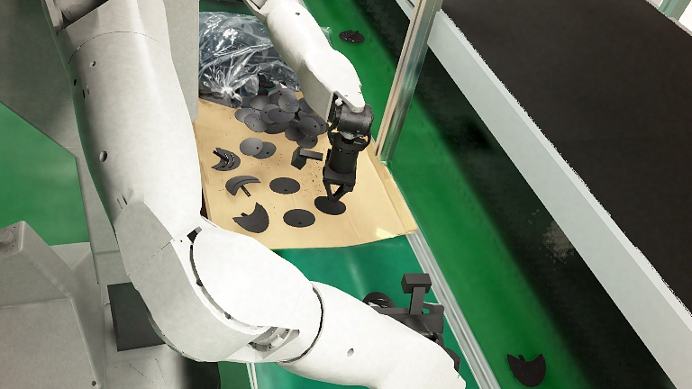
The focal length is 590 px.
Q: What's the difference between how far the black oval disc seen at x=323, y=202 is and how far the point at x=324, y=334 is from the camera? Round it.
A: About 68 cm
Q: depth of the upright metal post seen at x=389, y=142
Round it.
A: About 143 cm
Q: Could you check if the dark oval disc seen at x=289, y=216 is closer to the camera than 200 cm?
A: Yep
Q: Distance between the dark oval disc seen at x=289, y=216 and the black oval disc seen at x=323, y=202 please
Round it.
A: About 8 cm
Q: What's the z-distance of the point at x=30, y=311 from the camera? Round it.
A: About 135 cm
Q: quick q: the point at x=527, y=318 farther from cam than the point at x=80, y=245?
A: Nope
Q: How long would a straight line from the upright metal post seen at x=389, y=142 to the point at x=30, y=311 be? Round it.
A: About 91 cm
Q: What's the depth to the point at x=409, y=217? Round it.
A: About 134 cm
